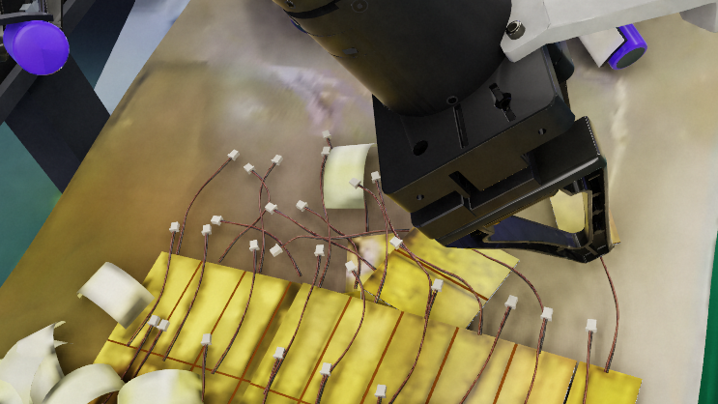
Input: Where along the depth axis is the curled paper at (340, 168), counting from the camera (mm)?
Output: 390
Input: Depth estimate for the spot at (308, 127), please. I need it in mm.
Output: 433
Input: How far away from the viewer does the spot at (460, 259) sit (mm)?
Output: 356
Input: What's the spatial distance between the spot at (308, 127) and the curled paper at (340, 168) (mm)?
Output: 51
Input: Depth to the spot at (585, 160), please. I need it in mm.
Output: 267
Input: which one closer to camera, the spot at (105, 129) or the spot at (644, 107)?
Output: spot at (644, 107)
